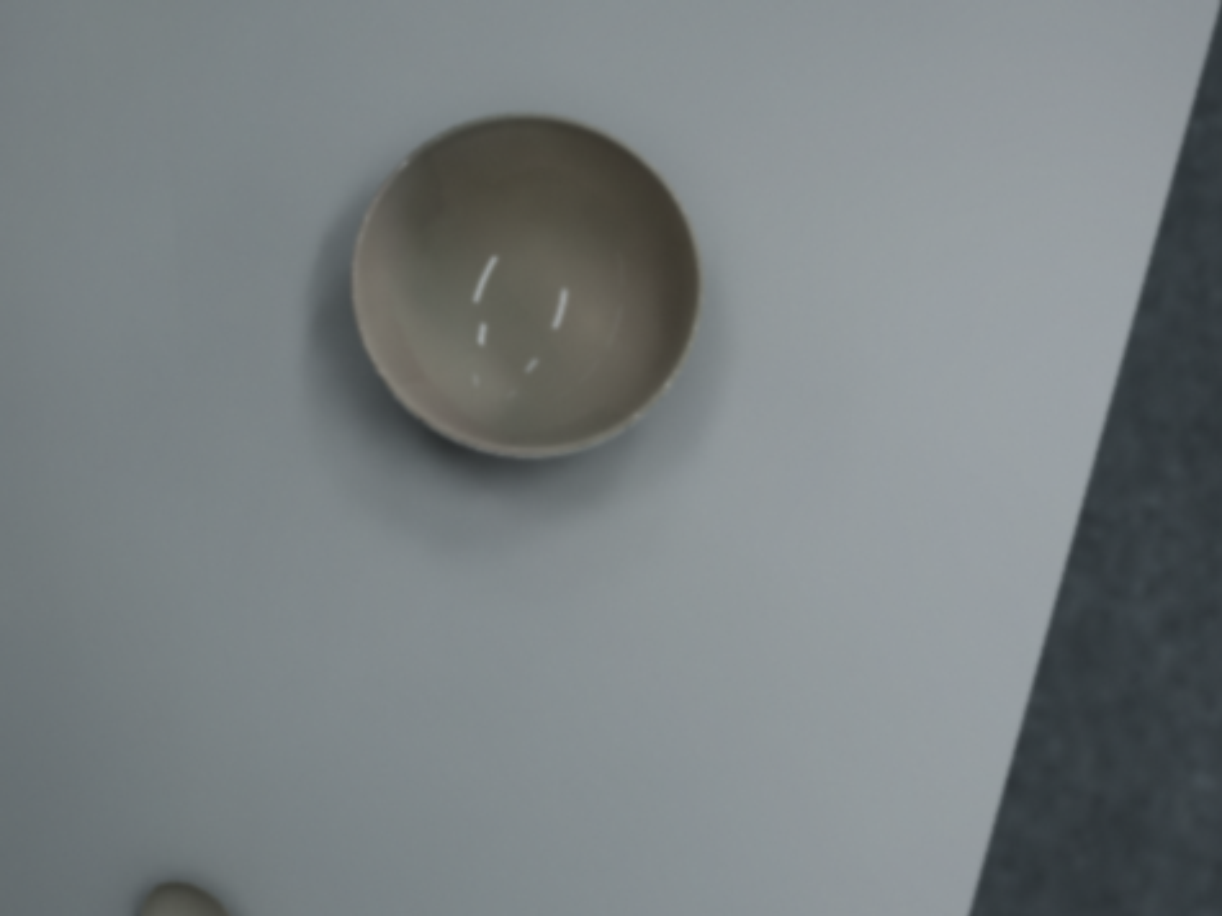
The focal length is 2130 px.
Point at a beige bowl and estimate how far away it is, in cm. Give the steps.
Position in the image: (482, 302)
Edges: (370, 205), (684, 362)
Size in pixels = √((684 − 370)² + (362 − 205)²) = 351 px
Real size ≈ 15.1 cm
Depth = focal length × real size / size in pixels = 2130 × 15.1 / 351 = 91.6 cm
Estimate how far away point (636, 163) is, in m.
0.937
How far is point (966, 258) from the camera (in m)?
1.012
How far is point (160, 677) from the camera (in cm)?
94.0
